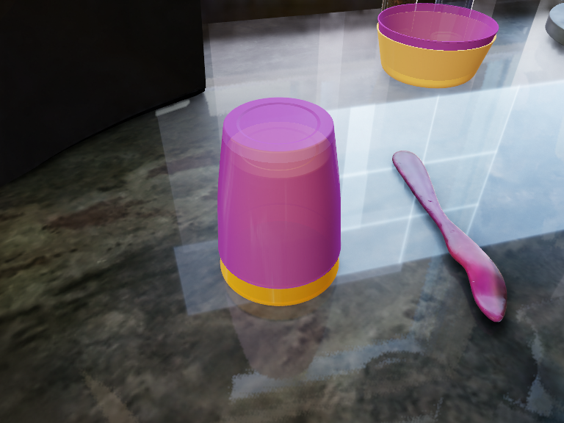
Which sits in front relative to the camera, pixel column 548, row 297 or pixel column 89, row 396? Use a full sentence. Between pixel column 548, row 297 and pixel column 89, row 396, the one that comes first in depth is pixel column 89, row 396.
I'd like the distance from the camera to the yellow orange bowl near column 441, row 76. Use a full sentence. The distance from the camera to the yellow orange bowl near column 441, row 76 is 45.5 cm.
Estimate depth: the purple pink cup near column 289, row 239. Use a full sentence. The purple pink cup near column 289, row 239 has a depth from the camera of 23.4 cm.
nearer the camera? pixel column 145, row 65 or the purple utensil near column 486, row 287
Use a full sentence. Of the two, pixel column 145, row 65 and the purple utensil near column 486, row 287, the one nearest the camera is the purple utensil near column 486, row 287.
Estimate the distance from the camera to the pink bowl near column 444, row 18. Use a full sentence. The range from the camera to the pink bowl near column 444, row 18 is 52.0 cm.
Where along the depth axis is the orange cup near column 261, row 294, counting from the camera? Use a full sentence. The orange cup near column 261, row 294 appears at a camera distance of 26.0 cm.
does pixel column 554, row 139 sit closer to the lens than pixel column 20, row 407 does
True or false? False
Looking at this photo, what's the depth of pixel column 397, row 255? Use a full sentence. Seen from the camera, pixel column 397, row 255 lies at a depth of 29.4 cm.
